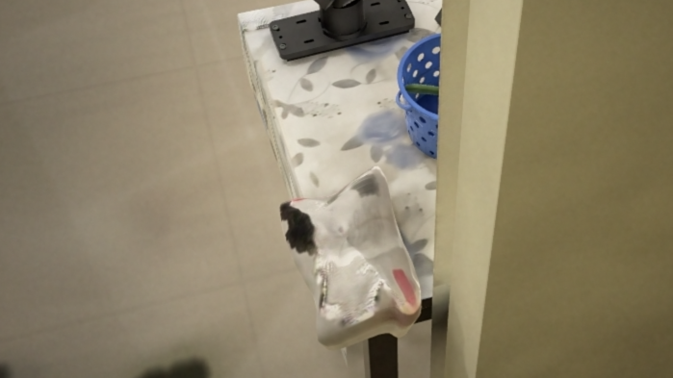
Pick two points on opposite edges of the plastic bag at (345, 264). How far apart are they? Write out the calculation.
True span ≈ 12.2 cm
Endpoints: (302, 278), (405, 246)
Span in the image = √((405 − 302)² + (278 − 246)²) = 108 px
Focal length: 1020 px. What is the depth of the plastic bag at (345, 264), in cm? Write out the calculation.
Distance = focal length × true span / span in the image = 1020 × 12.2 / 108 = 115.2 cm
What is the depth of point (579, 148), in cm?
83.5
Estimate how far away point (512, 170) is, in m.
0.829
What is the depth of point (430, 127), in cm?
127.3
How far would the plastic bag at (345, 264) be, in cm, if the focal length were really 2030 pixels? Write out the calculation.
Distance = focal length × true span / span in the image = 2030 × 12.2 / 108 = 229.3 cm
